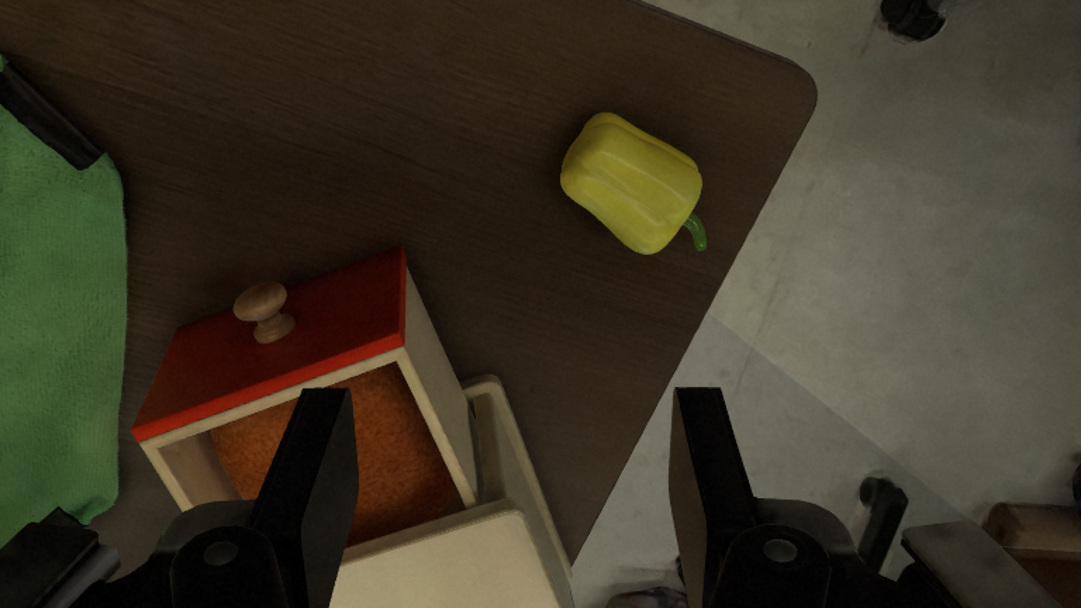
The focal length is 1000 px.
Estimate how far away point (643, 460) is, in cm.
148.5
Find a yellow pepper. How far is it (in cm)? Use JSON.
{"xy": [646, 200], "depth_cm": 43.0}
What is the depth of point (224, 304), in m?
0.473
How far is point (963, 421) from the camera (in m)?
1.538
